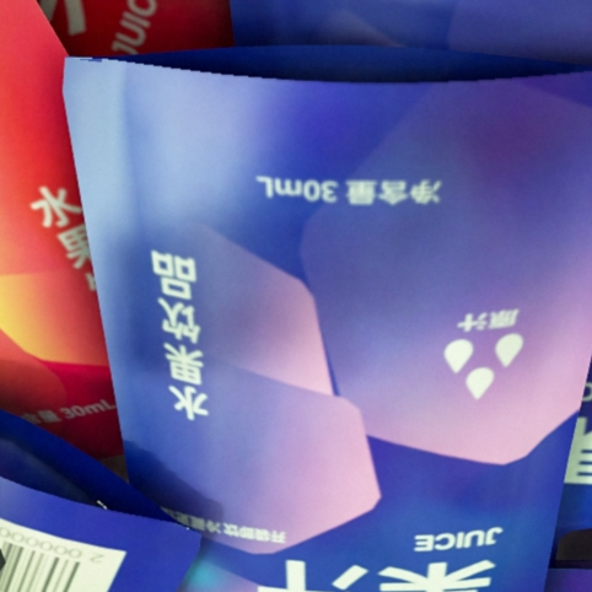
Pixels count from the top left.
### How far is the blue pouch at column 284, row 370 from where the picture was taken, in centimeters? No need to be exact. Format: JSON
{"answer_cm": 12}

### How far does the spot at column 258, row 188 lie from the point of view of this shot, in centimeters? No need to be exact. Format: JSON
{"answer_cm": 10}

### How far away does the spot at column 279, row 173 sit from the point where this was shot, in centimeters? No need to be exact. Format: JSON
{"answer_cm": 10}

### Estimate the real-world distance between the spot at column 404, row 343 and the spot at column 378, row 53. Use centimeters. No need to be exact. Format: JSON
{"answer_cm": 4}

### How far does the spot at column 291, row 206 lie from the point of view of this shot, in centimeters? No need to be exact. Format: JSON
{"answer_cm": 10}

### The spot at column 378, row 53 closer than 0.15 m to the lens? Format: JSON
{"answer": true}

